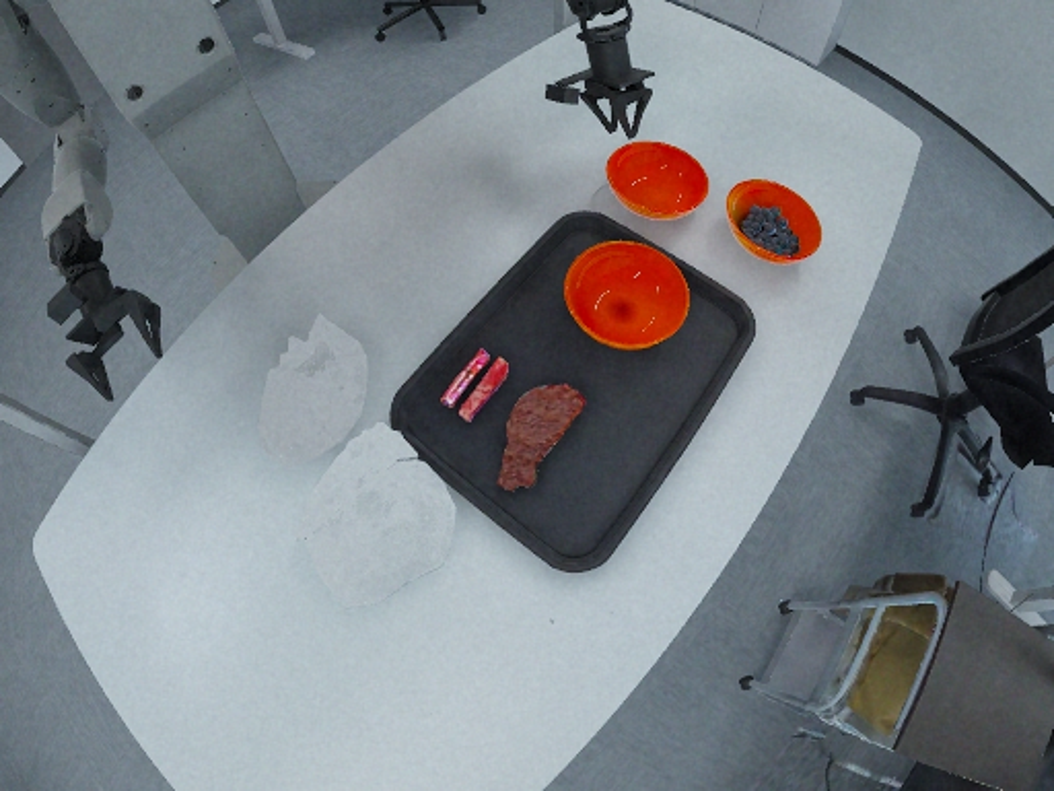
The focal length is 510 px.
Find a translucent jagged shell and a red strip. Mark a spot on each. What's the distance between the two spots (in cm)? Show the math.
Translucent jagged shell: pixel (297, 394), depth ≈ 55.9 cm
Red strip: pixel (474, 402), depth ≈ 59.5 cm
Offset in the image plane ≈ 20.9 cm
Depth offset = 59.5 - 55.9 = 3.6 cm
Distance = √(offset in the image plane² + depth offset²) = √(20.9² + 3.6²) = 21.2 cm
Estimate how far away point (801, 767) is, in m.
1.025
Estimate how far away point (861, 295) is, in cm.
66.0
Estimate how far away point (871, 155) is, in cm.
78.3
